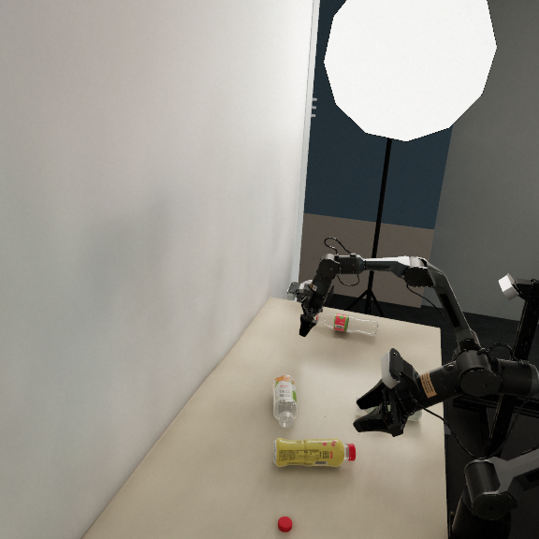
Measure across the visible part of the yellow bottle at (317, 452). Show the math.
Actual size ≈ 18.4 cm
Edge pixels: (273, 452), (350, 452)
Size in pixels = 350 − 273 = 77 px
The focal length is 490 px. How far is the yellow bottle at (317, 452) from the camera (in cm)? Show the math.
Distance from the camera = focal length × actual size ÷ size in pixels = 490 × 18.4 ÷ 77 = 117.1 cm
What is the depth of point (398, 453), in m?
1.231
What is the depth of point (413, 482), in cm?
114.4
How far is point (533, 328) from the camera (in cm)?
108.9
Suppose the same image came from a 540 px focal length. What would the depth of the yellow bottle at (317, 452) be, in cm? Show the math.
Distance from the camera = focal length × actual size ÷ size in pixels = 540 × 18.4 ÷ 77 = 129.0 cm
